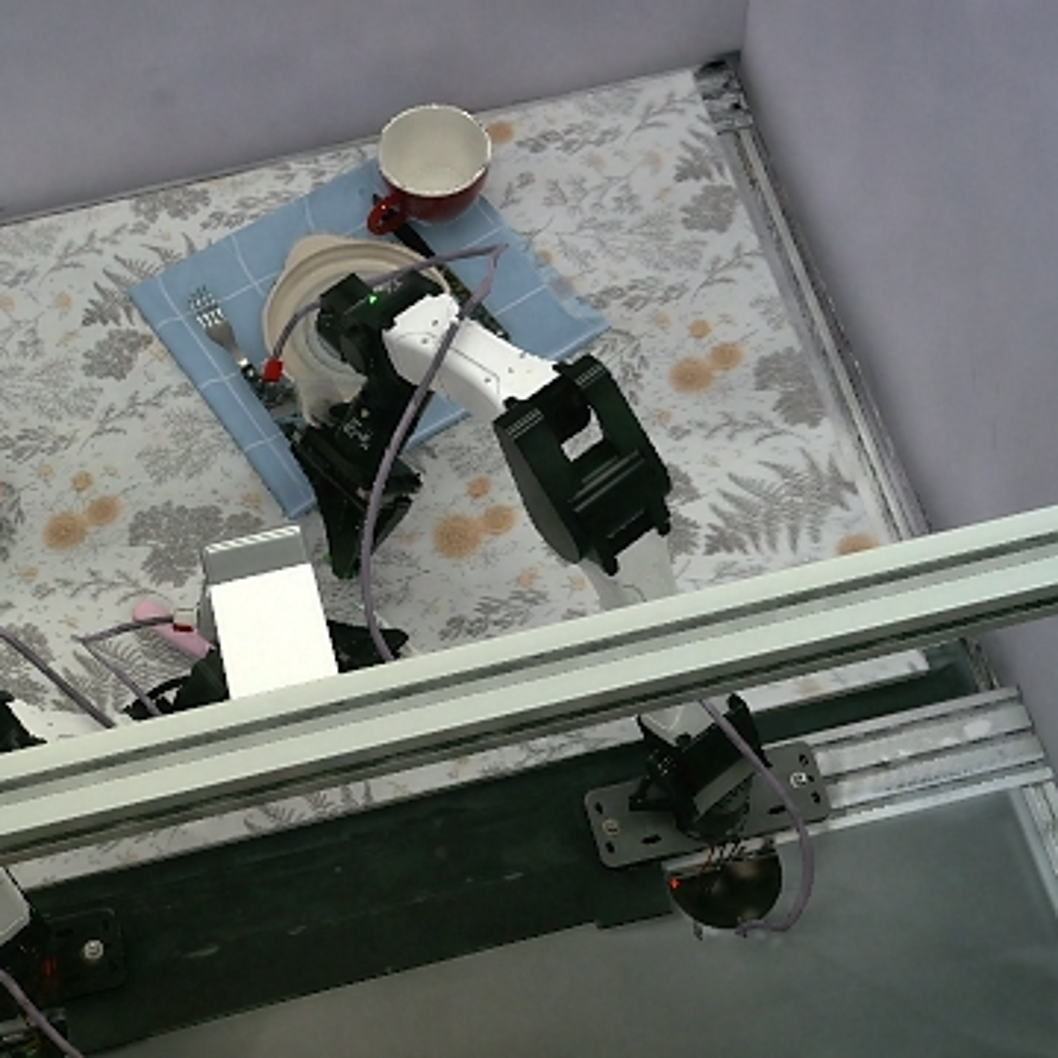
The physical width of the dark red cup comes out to 0.1 m.
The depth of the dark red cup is 2.0 m.
